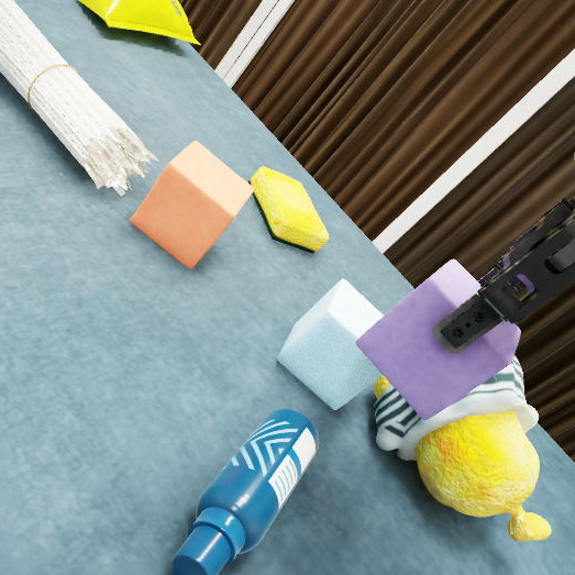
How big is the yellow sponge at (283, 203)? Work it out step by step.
True size ≈ 11.1 cm
Edge pixels: (265, 167), (307, 251)
Size in pixels = √((307 - 265)² + (251 - 167)²) = 94 px
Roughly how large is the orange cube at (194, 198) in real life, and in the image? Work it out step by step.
True size ≈ 9.4 cm
Edge pixels: (158, 244), (223, 163)
Size in pixels = √((223 - 158)² + (244 - 163)²) = 104 px
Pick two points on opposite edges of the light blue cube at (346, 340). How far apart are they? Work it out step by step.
True size ≈ 9.4 cm
Edge pixels: (304, 383), (377, 310)
Size in pixels = √((377 - 304)² + (383 - 310)²) = 103 px
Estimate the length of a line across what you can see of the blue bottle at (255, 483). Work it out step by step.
True size ≈ 4.3 cm
Edge pixels: (228, 461), (282, 505)
Size in pixels = √((282 - 228)² + (505 - 461)²) = 70 px
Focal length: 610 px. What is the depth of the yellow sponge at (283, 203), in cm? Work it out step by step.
Depth = focal length · true size / size in pixels = 610 · 11.1 / 94 = 72.0 cm
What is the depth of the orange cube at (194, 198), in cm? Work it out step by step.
Depth = focal length · true size / size in pixels = 610 · 9.4 / 104 = 55.1 cm
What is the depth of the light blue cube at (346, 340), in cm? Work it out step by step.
Depth = focal length · true size / size in pixels = 610 · 9.4 / 103 = 55.7 cm
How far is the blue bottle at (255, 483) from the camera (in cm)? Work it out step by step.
Depth = focal length · true size / size in pixels = 610 · 4.3 / 70 = 37.5 cm
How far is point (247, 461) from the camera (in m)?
0.38
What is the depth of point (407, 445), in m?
0.53
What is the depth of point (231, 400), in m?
0.47
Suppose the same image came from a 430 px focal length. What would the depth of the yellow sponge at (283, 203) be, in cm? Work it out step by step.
Depth = focal length · true size / size in pixels = 430 · 11.1 / 94 = 50.8 cm
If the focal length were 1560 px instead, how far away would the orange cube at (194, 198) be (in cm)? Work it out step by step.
Depth = focal length · true size / size in pixels = 1560 · 9.4 / 104 = 141.0 cm
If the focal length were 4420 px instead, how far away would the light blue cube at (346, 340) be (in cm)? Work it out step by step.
Depth = focal length · true size / size in pixels = 4420 · 9.4 / 103 = 403.4 cm
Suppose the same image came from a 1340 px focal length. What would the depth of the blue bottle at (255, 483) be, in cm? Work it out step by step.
Depth = focal length · true size / size in pixels = 1340 · 4.3 / 70 = 82.3 cm
